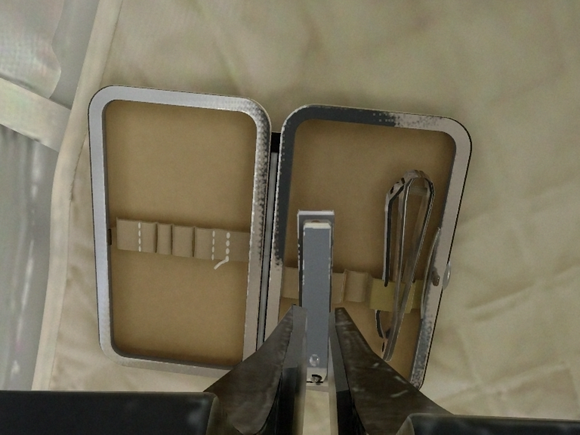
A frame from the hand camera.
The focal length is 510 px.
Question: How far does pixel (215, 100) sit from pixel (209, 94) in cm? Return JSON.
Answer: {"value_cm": 0.3}

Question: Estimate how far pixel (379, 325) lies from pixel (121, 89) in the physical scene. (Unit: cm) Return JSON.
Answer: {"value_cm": 11.8}

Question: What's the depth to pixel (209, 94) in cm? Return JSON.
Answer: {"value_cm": 16.0}

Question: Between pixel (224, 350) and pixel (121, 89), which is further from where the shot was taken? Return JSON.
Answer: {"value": "pixel (224, 350)"}

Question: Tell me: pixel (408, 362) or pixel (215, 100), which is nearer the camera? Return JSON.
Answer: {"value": "pixel (215, 100)"}

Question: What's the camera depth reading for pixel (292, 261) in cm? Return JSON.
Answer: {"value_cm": 18.2}

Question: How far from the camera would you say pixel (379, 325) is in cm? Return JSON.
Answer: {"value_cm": 18.0}

